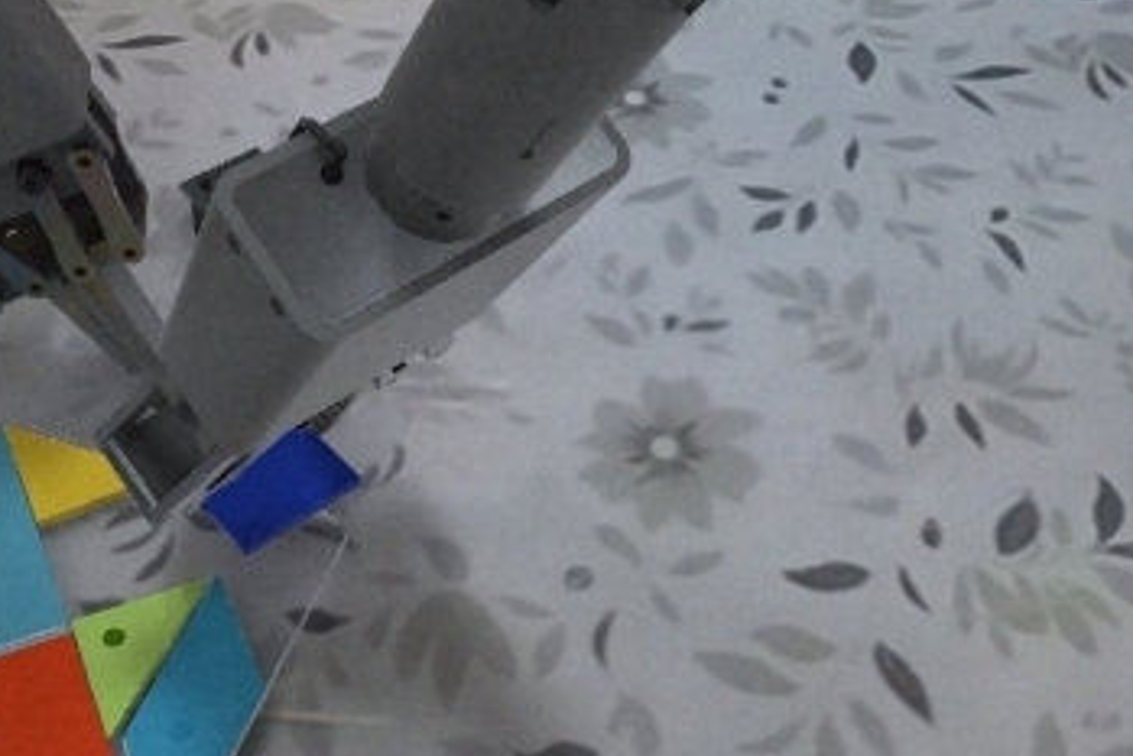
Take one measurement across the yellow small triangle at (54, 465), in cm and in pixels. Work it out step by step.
Real size ~ 2.8 cm
Edge pixels: (23, 476), (96, 451)
Size in pixels = sqrt((96 - 23)**2 + (476 - 451)**2) = 77 px
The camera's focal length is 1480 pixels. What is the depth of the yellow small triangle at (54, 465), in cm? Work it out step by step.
Depth = focal length * real size / size in pixels = 1480 * 2.8 / 77 = 53.8 cm
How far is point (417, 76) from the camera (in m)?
0.285
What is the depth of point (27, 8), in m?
0.462
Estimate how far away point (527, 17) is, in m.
0.249
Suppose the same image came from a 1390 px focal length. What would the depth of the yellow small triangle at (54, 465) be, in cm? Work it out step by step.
Depth = focal length * real size / size in pixels = 1390 * 2.8 / 77 = 50.5 cm
